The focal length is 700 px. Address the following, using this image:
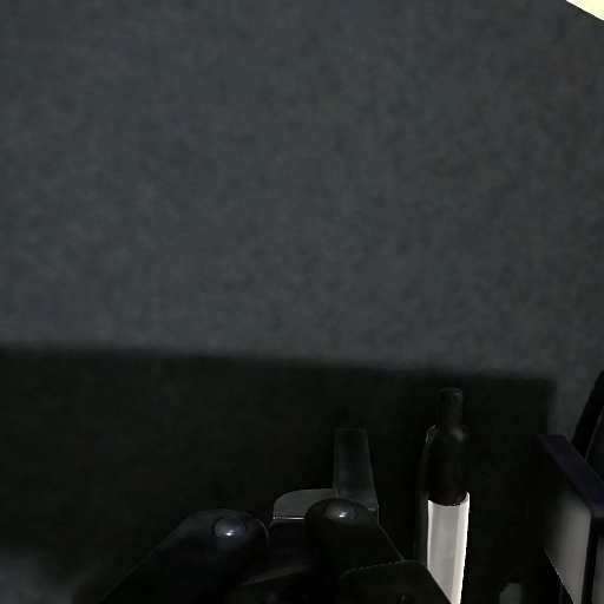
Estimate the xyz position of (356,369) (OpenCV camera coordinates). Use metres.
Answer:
(0.013, 0.016, 0.166)

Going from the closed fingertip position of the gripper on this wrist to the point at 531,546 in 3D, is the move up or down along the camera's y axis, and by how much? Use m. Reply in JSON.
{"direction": "down", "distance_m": 0.028}

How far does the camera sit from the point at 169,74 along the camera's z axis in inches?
5.54

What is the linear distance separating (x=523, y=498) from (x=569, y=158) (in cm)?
8.9

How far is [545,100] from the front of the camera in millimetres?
164

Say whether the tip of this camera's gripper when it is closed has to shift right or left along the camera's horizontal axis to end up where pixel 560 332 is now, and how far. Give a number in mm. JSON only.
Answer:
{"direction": "right", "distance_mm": 32}

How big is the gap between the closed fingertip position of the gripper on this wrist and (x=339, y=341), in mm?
40

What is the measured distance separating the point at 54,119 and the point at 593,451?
147 mm

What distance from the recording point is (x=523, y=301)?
17.4 centimetres

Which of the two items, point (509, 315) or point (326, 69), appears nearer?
point (326, 69)

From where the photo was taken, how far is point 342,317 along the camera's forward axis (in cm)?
16.2

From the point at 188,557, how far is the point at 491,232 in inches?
4.10

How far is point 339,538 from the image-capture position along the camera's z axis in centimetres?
11.2

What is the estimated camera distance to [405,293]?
0.165 meters

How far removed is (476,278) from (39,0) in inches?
4.39

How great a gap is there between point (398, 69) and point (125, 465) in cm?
10.6

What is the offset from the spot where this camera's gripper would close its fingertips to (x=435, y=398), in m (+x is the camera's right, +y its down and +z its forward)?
(-0.001, -0.016, 0.007)

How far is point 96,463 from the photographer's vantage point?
15.4cm

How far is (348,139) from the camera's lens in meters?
0.154

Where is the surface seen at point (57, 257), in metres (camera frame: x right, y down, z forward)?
(-0.050, -0.009, 0.142)

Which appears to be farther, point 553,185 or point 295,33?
point 553,185

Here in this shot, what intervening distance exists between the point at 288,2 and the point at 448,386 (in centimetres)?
9.6

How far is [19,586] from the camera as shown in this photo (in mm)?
155

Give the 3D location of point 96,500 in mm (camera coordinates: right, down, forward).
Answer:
(-46, 44, 155)

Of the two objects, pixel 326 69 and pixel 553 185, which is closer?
pixel 326 69
